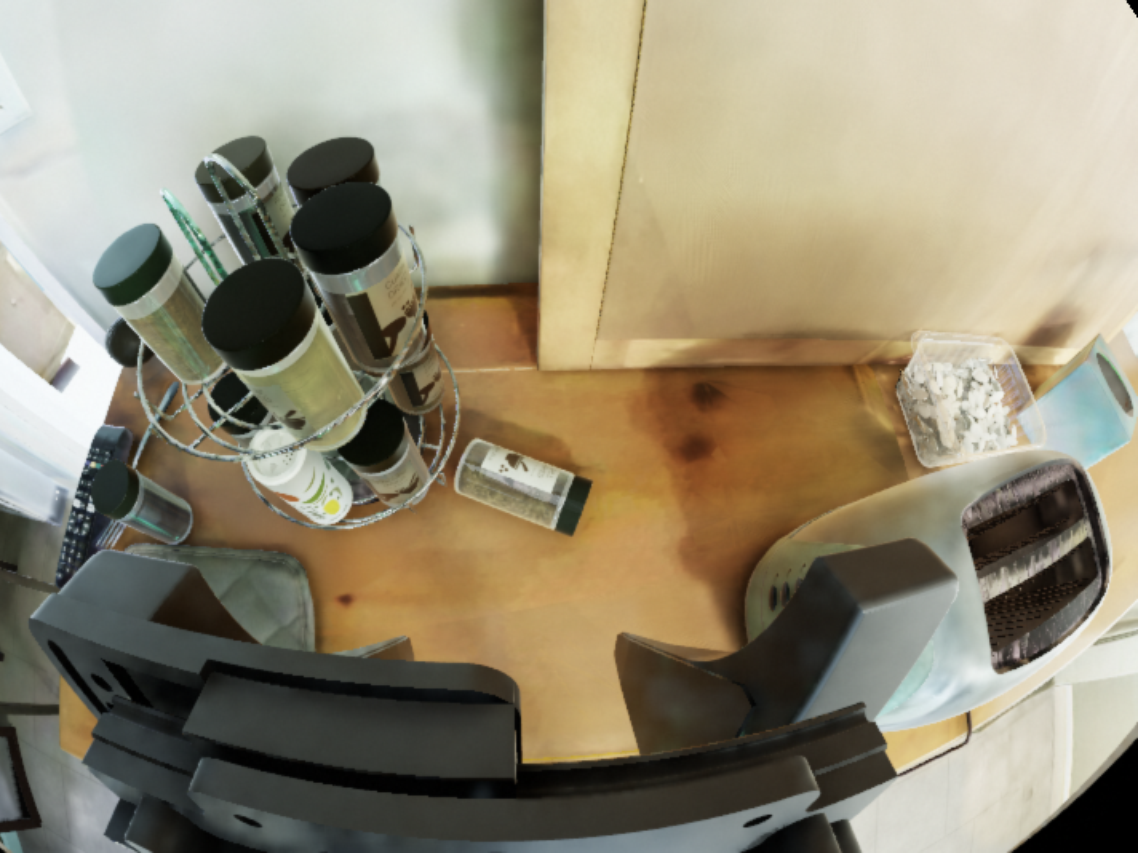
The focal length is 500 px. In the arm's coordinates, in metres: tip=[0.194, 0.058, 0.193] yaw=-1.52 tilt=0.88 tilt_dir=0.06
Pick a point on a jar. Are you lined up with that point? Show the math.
Jar: pixel (167, 336)
Where the gripper would land, going straight down: (519, 646)
Gap right in the picture ≈ -0.176 m
Gap up in the picture ≈ 0.132 m
Picture right, in the arm's axes = (cos(yaw), sin(yaw)) = (cos(-1.52), sin(-1.52)) = (0.051, -0.999)
Picture up, in the arm's axes = (-sin(yaw), cos(yaw)) = (0.999, 0.051)
Move = gap right × picture right + gap up × picture up = -0.176 × (0.051, -0.999) + 0.132 × (0.999, 0.051) = (0.123, 0.183) m
Goal = tip + move = (0.194, 0.058) + (0.123, 0.183) = (0.317, 0.241) m
Distance to move = √(0.123² + 0.183²) = 0.220 m
Lined up (within 0.02 m)? 0.220 ≥ 0.02, so no
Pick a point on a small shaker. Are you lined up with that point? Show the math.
Small shaker: pixel (542, 502)
Where the gripper would land, going straight down: (519, 646)
Gap right in the picture ≈ 0.019 m
Gap up in the picture ≈ 0.095 m
Picture right, in the arm's axes = (cos(yaw), sin(yaw)) = (cos(-1.52), sin(-1.52)) = (0.051, -0.999)
Picture up, in the arm's axes = (-sin(yaw), cos(yaw)) = (0.999, 0.051)
Move = gap right × picture right + gap up × picture up = 0.019 × (0.051, -0.999) + 0.095 × (0.999, 0.051) = (0.096, -0.014) m
Goal = tip + move = (0.194, 0.058) + (0.096, -0.014) = (0.290, 0.044) m
Distance to move = √(0.096² + (-0.014)²) = 0.097 m
Lined up (within 0.02 m)? 0.097 ≥ 0.02, so no
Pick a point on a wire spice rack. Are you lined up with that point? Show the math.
Wire spice rack: pixel (417, 422)
Where the gripper would land, going straight down: (519, 646)
Gap right in the picture ≈ -0.077 m
Gap up in the picture ≈ 0.173 m
Picture right, in the arm's axes = (cos(yaw), sin(yaw)) = (cos(-1.52), sin(-1.52)) = (0.051, -0.999)
Picture up, in the arm's axes = (-sin(yaw), cos(yaw)) = (0.999, 0.051)
Move = gap right × picture right + gap up × picture up = -0.077 × (0.051, -0.999) + 0.173 × (0.999, 0.051) = (0.169, 0.086) m
Goal = tip + move = (0.194, 0.058) + (0.169, 0.086) = (0.363, 0.144) m
Distance to move = √(0.169² + 0.086²) = 0.190 m
Lined up (within 0.02 m)? 0.190 ≥ 0.02, so no
